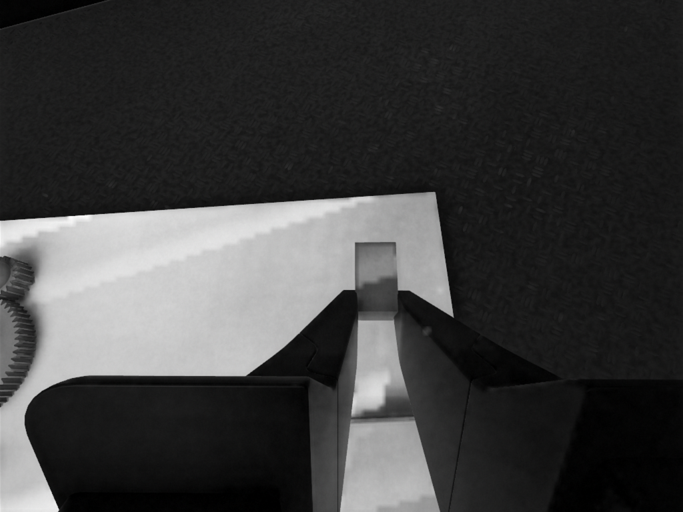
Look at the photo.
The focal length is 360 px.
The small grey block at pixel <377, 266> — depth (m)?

Depth: 0.106 metres.

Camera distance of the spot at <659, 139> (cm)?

20.7 centimetres.

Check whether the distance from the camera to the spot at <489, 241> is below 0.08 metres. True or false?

False

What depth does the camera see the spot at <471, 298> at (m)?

The camera is 0.184 metres from the spot at <471, 298>.

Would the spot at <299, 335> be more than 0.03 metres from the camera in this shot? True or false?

True

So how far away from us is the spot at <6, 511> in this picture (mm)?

The spot at <6, 511> sits about 158 millimetres away.

